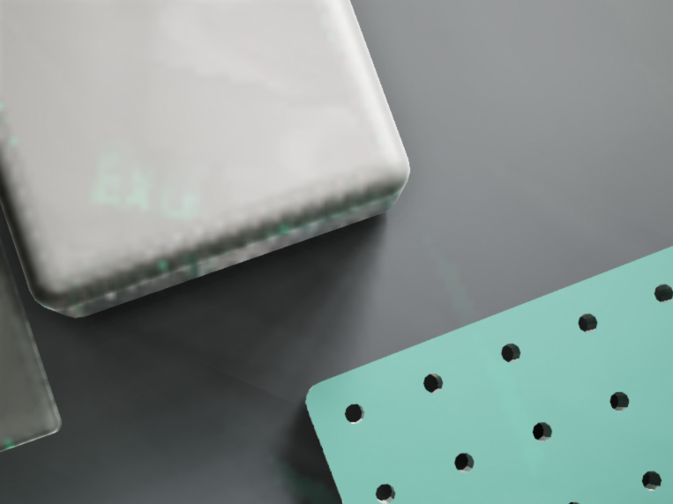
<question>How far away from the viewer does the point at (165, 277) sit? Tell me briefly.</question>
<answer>Maybe 14.4 inches.</answer>
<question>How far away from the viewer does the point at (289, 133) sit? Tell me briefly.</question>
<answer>Maybe 14.0 inches.</answer>
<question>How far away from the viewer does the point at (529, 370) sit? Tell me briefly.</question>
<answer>Maybe 15.3 inches.</answer>
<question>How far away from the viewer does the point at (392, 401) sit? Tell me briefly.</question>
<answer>Maybe 15.2 inches.</answer>
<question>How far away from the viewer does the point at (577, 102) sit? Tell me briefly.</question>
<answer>Maybe 16.2 inches.</answer>
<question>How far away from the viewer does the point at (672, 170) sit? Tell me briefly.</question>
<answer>Maybe 16.2 inches.</answer>
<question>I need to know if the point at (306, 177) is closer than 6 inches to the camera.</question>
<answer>no</answer>
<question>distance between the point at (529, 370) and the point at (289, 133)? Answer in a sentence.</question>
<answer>The distance is about 4.1 inches.</answer>
